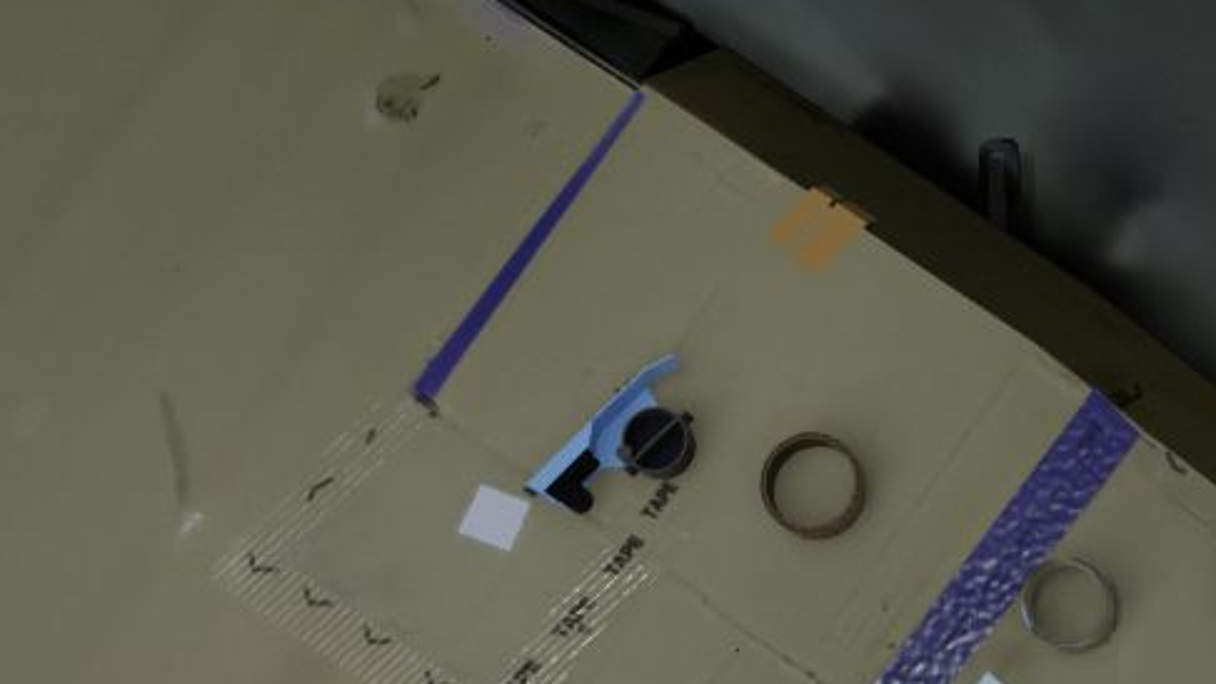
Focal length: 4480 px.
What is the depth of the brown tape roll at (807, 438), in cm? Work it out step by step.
Actual size: about 10.6 cm
Opposite edges: (774, 447), (851, 523)
Apparent size = sqrt((851 - 774)^2 + (523 - 447)^2) = 108 px
Distance from the camera = focal length * actual size / apparent size = 4480 * 10.6 / 108 = 439.7 cm
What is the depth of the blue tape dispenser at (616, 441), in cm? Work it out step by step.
Actual size: about 8.4 cm
Opposite edges: (593, 417), (652, 479)
Apparent size = sqrt((652 - 593)^2 + (479 - 417)^2) = 86 px
Distance from the camera = focal length * actual size / apparent size = 4480 * 8.4 / 86 = 437.6 cm
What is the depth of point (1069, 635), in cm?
434.2
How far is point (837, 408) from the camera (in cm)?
442.1
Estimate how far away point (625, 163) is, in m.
4.506
